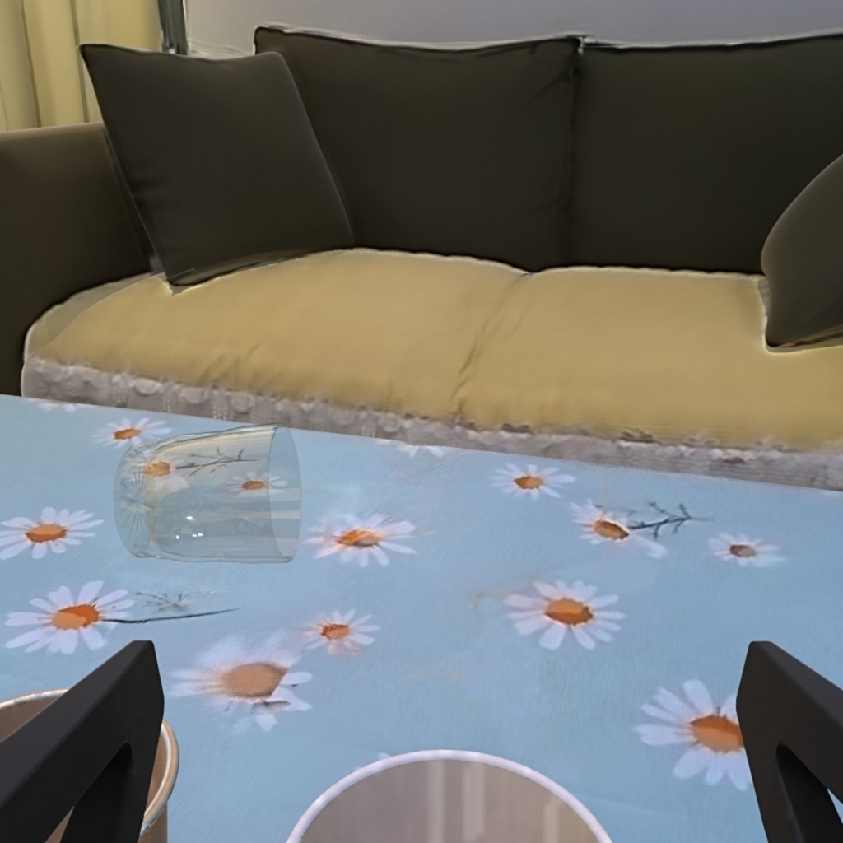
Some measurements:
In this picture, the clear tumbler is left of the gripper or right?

left

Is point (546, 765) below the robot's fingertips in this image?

yes

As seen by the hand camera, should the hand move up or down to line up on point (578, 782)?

down

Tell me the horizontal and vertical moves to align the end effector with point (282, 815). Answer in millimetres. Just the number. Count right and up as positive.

(-56, -188)

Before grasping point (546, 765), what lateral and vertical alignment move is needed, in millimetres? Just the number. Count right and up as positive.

(+46, -192)

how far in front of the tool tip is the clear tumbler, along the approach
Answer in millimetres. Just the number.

282

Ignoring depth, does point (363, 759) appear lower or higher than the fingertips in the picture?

lower

